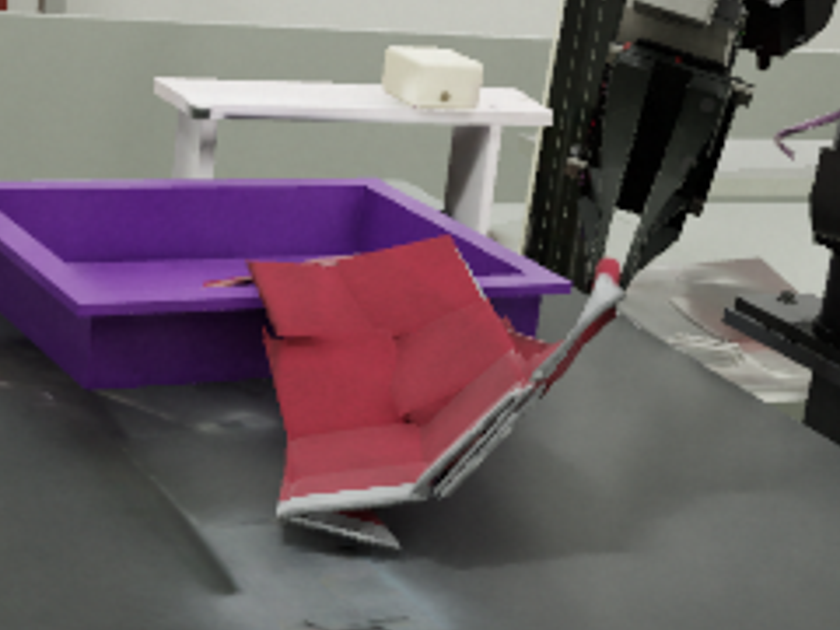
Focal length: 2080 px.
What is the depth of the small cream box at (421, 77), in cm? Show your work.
Actual span ≈ 8.1 cm
Opposite edges: (385, 75), (482, 82)
Apparent span = √((482 − 385)² + (82 − 75)²) = 97 px
Distance from the camera = focal length × actual span / apparent span = 2080 × 8.1 / 97 = 173.7 cm
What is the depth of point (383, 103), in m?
1.675
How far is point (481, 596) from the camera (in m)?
1.051
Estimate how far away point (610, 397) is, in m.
1.387
